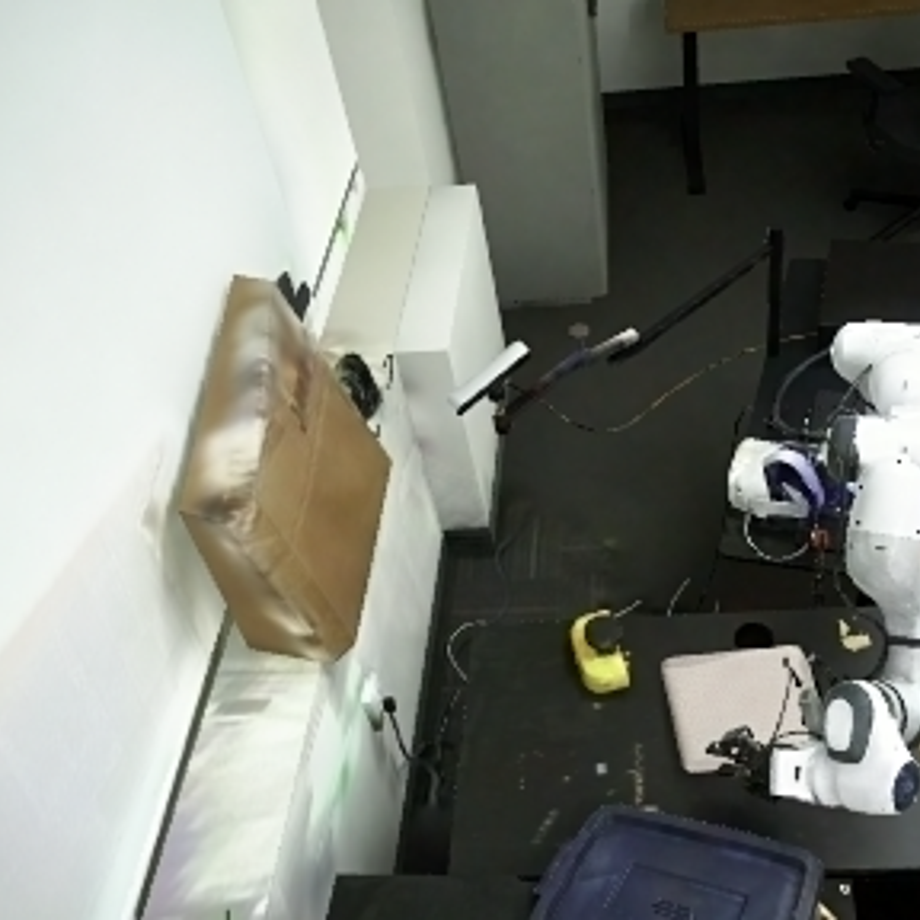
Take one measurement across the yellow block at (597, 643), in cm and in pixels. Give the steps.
Real size: about 13.9 cm
Edge pixels: (594, 613), (604, 692)
Apparent size = sqrt((604 - 594)^2 + (692 - 613)^2) = 80 px
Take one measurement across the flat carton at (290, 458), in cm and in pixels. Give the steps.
Real size: about 61.1 cm
Edge pixels: (253, 648), (314, 342)
Apparent size = sqrt((314 - 253)^2 + (648 - 342)^2) = 312 px
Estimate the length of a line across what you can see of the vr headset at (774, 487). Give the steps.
Real size: about 17.7 cm
Edge pixels: (729, 487), (820, 487)
Apparent size = 820 - 729 = 91 px
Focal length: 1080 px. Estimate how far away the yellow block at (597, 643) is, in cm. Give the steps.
Depth = focal length * real size / apparent size = 1080 * 13.9 / 80 = 187.7 cm
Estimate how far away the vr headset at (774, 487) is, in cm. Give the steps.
Depth = focal length * real size / apparent size = 1080 * 17.7 / 91 = 210.1 cm
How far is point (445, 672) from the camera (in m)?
2.876
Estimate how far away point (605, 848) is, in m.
1.633
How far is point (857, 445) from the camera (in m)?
1.601
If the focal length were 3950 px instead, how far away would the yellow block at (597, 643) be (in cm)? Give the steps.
Depth = focal length * real size / apparent size = 3950 * 13.9 / 80 = 686.3 cm
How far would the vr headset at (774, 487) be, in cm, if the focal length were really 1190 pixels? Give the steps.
Depth = focal length * real size / apparent size = 1190 * 17.7 / 91 = 231.5 cm
